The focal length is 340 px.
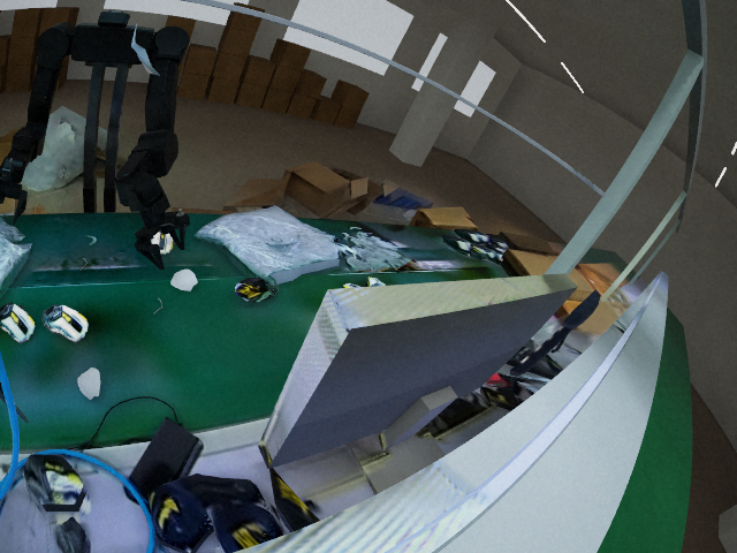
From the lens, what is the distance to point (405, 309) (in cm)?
30.5

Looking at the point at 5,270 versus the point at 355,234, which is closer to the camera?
the point at 5,270

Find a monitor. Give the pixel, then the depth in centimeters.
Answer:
(393, 339), 31.0 centimeters

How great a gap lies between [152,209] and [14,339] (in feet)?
1.399

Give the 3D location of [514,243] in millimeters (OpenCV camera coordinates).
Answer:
(895, -202, 1945)

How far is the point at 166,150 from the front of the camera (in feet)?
2.401

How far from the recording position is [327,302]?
282 millimetres

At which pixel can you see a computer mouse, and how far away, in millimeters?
(14, 318), 412 millimeters

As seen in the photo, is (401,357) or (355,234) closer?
(401,357)

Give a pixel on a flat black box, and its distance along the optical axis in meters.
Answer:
(174, 456), 0.448 meters

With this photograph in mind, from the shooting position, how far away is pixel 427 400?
548 millimetres

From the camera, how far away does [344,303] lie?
276 mm

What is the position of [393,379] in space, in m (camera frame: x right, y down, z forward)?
(0.030, 0.125, 0.399)

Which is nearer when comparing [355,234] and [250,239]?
[250,239]

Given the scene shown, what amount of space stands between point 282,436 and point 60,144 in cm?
244.1

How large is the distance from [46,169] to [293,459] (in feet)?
7.968

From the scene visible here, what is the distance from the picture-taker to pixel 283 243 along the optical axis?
40.04 inches

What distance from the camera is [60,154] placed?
4.873 feet

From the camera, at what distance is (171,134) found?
2.572ft

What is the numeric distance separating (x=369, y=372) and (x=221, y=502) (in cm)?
34.4
